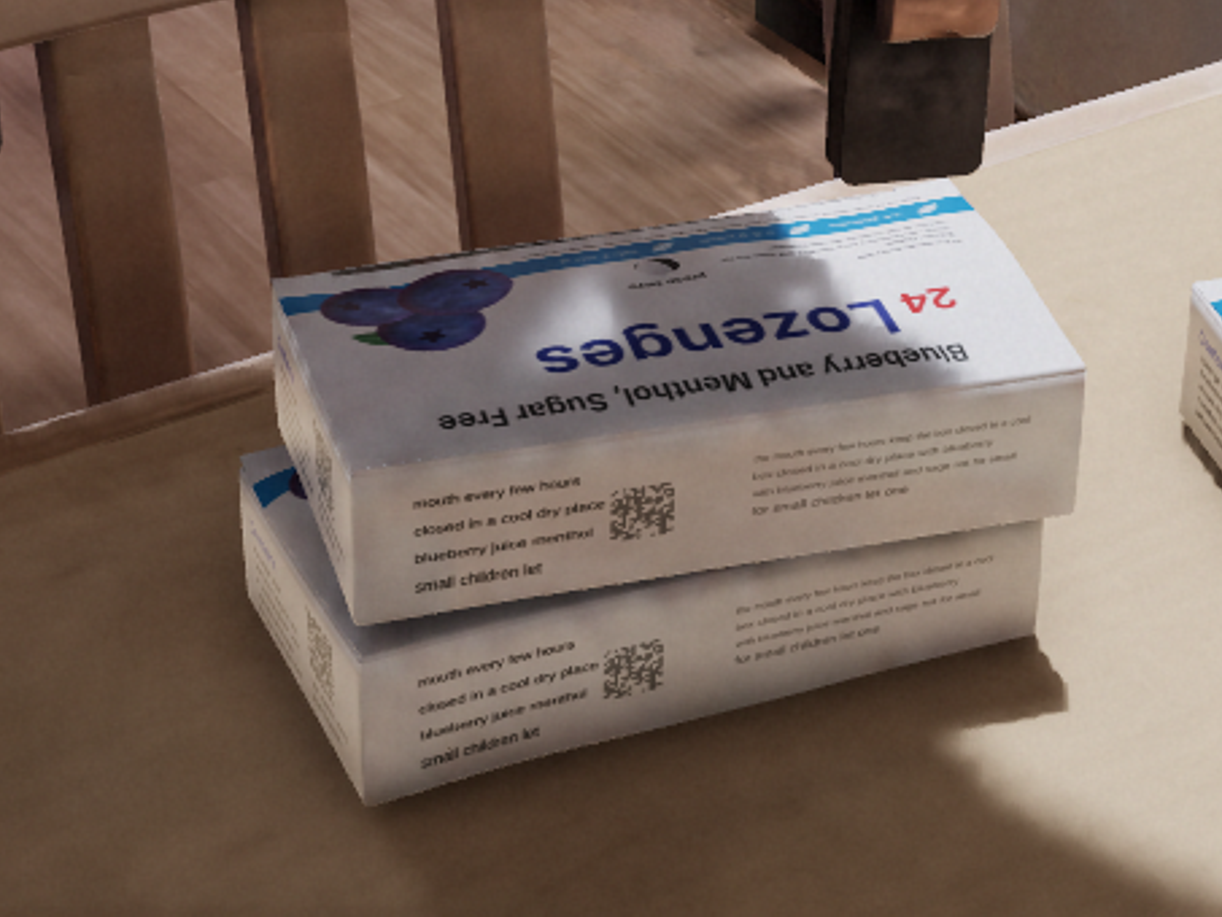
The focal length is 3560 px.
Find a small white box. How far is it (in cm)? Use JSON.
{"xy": [524, 430], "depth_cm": 54.9}
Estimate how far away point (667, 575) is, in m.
0.567
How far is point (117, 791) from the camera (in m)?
0.565
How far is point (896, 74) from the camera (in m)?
0.505
